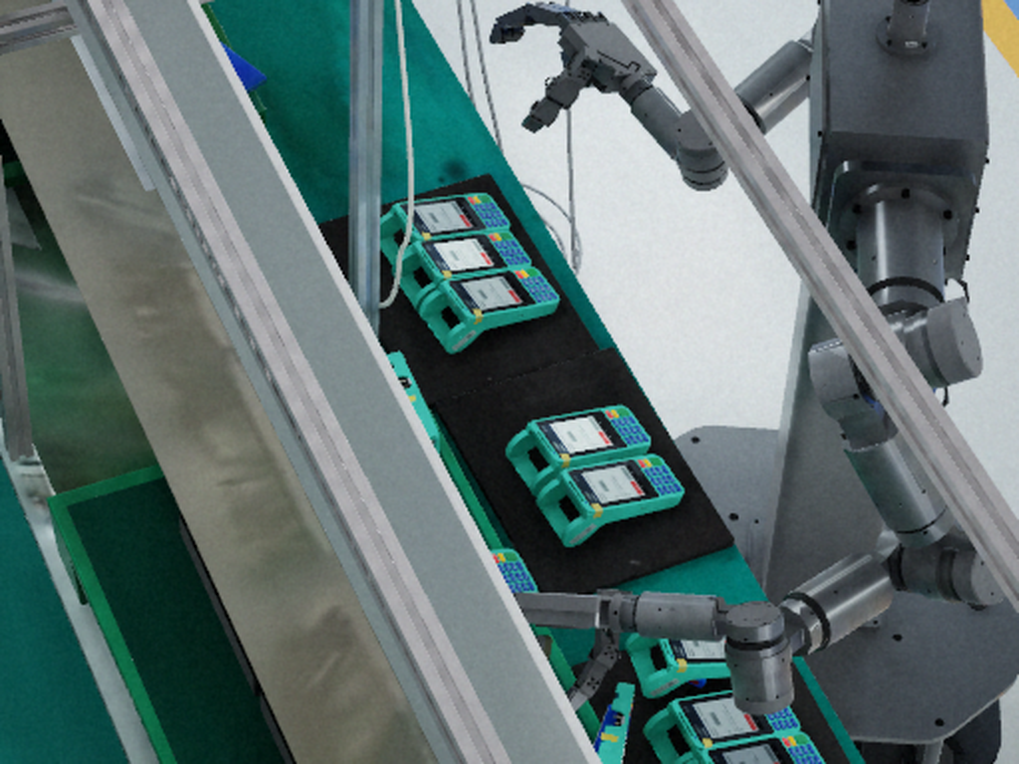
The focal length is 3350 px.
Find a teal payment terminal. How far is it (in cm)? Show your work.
Location: (653, 480)
Edges: (547, 517), (668, 468)
Apparent span = sqrt((668 - 547)**2 + (517 - 468)**2) = 131 px
True span ~ 16.6 cm
Depth = focal length * true span / apparent span = 3350 * 16.6 / 131 = 424.5 cm
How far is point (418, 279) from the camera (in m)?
4.40
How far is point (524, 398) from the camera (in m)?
4.27
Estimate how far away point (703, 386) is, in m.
5.26
